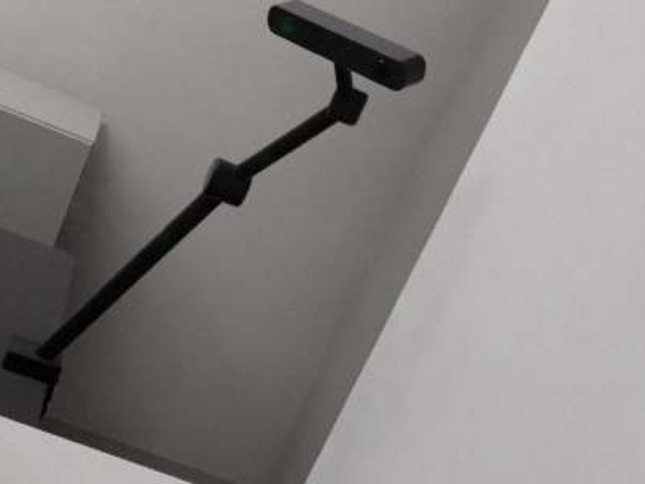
Measured from the camera, the farther of the spot at pixel (469,239) and the spot at pixel (572,339) is the spot at pixel (469,239).
The image puts the spot at pixel (551,460) at a depth of 80 centimeters.
The spot at pixel (644,444) lies at roughly 71 centimeters from the camera.
A string stretched from the spot at pixel (610,231) to the spot at pixel (572,339) would measure 8 centimeters.
